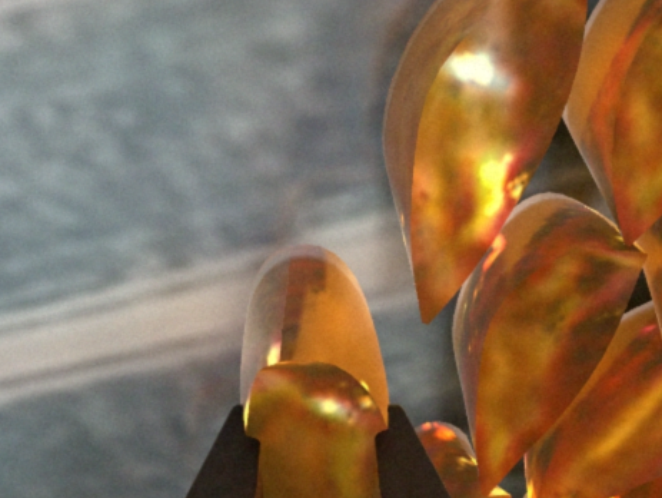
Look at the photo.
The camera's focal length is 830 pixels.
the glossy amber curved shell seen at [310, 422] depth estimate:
4 inches
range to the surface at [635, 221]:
5 inches
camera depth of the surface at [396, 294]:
7 inches
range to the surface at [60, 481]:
7 inches
